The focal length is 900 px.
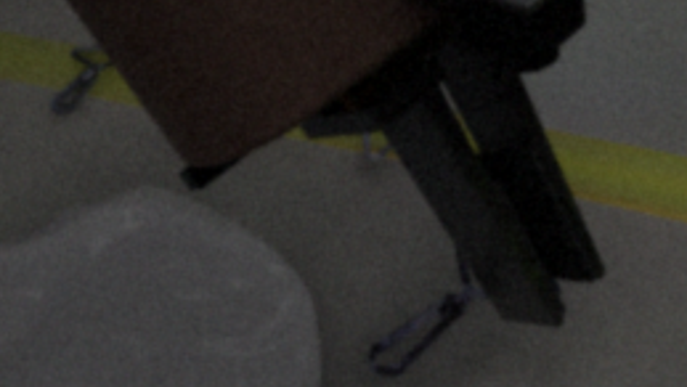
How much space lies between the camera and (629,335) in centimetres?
31.4

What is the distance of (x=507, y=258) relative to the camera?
10.21 inches

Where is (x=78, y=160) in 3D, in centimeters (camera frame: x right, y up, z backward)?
(-12.6, 1.6, -46.0)

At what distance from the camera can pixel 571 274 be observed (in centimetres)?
28.1

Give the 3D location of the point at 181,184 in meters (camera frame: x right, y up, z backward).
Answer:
(-0.073, 0.004, -0.431)

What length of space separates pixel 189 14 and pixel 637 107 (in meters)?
0.280

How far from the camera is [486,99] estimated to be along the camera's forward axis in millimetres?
264

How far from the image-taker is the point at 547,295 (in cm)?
26.3

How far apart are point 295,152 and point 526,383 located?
0.578 feet

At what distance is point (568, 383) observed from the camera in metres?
0.304

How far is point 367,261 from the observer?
36.9 cm

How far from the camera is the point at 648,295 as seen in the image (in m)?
0.327
